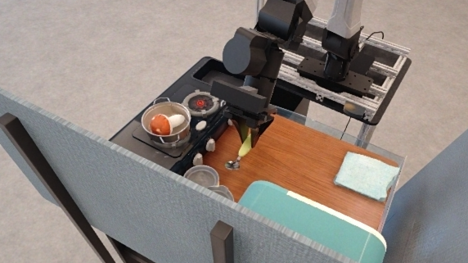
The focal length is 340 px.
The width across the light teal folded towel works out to 11.2 centimetres.
